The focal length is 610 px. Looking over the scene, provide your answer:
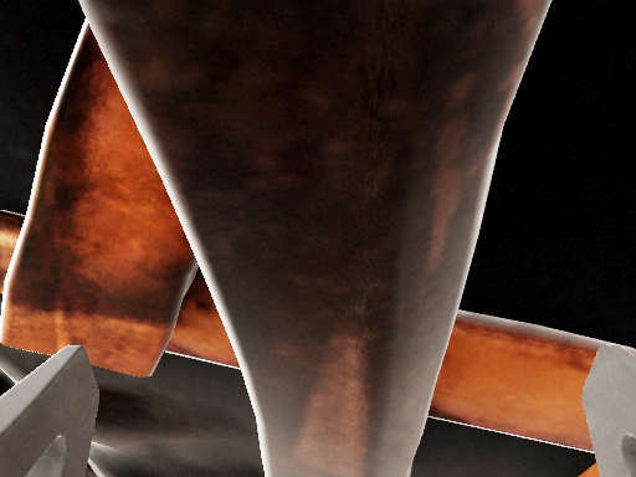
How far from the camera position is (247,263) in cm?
15.2

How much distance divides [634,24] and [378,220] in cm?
8.7

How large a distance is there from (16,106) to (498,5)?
0.194 m

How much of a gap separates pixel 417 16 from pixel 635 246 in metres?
0.143

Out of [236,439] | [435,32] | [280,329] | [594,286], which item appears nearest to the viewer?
[435,32]

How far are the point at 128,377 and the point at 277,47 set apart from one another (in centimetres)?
28.8

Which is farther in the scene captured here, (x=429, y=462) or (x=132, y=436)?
(x=132, y=436)

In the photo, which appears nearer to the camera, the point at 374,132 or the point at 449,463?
the point at 374,132

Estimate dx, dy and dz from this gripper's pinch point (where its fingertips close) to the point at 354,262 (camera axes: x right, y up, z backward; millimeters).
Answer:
(4, 18, -31)

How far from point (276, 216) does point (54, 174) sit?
78mm

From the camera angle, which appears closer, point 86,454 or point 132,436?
point 86,454

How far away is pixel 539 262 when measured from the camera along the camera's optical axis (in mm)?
216

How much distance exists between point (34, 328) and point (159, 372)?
4.65 inches

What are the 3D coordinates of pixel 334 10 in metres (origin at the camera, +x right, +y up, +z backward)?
(0.003, 0.035, -0.095)

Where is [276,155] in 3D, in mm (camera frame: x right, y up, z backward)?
(-8, 16, -121)

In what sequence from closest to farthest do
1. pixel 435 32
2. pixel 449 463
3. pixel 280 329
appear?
pixel 435 32, pixel 280 329, pixel 449 463

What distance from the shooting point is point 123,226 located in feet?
0.609

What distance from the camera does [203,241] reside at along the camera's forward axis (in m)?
0.148

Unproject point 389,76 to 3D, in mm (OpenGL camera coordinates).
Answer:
(12, 27, -102)

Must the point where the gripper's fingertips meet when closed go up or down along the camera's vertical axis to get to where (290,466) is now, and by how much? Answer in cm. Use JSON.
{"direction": "down", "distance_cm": 7.1}

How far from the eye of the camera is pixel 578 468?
302 mm

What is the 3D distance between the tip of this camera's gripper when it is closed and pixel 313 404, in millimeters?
97

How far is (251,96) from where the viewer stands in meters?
0.110

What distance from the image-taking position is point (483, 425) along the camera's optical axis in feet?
0.853

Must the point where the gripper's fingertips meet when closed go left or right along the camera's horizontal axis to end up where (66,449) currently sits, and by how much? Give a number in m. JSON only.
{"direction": "left", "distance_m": 0.045}

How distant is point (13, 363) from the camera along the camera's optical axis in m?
0.363

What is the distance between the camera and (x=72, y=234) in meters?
0.192
